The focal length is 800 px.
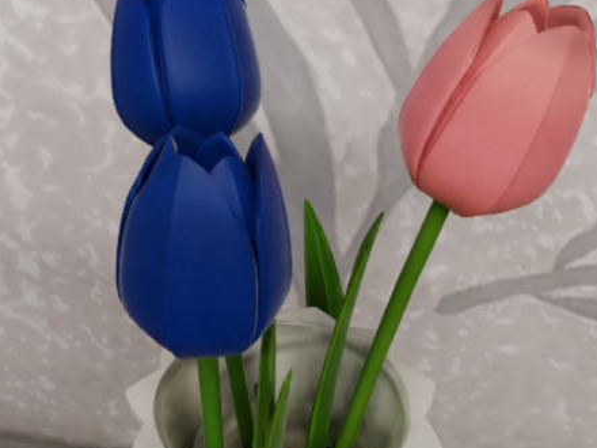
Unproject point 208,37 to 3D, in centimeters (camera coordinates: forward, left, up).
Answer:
(17.2, 1.9, 4.0)

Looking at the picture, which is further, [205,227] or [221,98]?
[221,98]

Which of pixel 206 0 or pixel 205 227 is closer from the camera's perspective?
pixel 205 227

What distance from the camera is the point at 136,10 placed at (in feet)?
0.566

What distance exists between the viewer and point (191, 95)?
0.564 ft

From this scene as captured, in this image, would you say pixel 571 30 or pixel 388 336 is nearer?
pixel 571 30

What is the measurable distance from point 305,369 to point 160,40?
3.81 inches

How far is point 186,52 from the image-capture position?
0.171m

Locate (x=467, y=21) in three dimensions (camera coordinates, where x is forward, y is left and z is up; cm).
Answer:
(15.6, -3.3, 4.0)

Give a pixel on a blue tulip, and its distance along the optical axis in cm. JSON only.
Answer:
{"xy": [172, 21], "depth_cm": 17.0}

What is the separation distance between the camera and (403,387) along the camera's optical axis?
19.2cm

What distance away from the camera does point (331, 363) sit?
0.197 m

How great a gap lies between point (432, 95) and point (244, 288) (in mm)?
53

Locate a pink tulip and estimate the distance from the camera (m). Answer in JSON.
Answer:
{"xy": [506, 94], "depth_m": 0.148}

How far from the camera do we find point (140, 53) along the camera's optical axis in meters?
0.172

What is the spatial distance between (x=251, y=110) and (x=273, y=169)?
3.9cm

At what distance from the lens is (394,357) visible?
201mm

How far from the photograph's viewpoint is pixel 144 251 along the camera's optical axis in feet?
0.473

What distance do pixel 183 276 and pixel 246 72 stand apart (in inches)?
2.28
